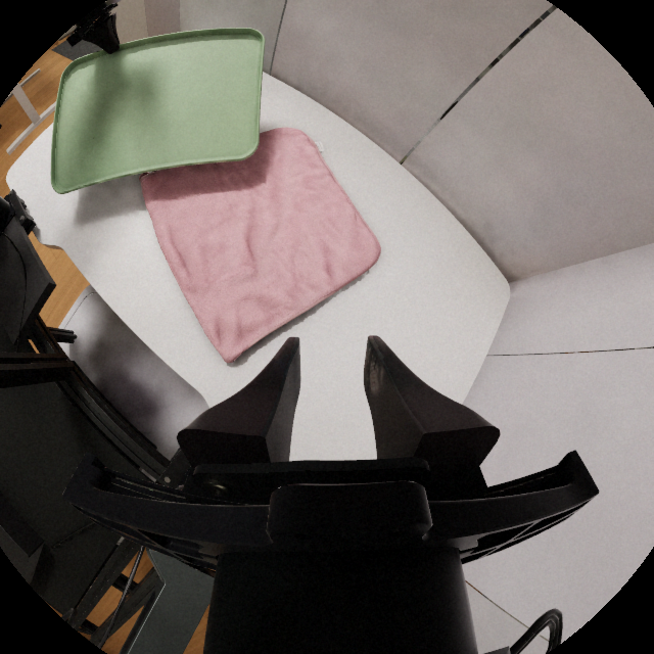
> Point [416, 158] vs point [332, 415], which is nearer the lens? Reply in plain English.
Point [332, 415] is the nearer one.
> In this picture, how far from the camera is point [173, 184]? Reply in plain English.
Its depth is about 36.0 cm.
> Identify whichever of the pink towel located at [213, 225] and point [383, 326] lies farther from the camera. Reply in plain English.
Point [383, 326] is further away.
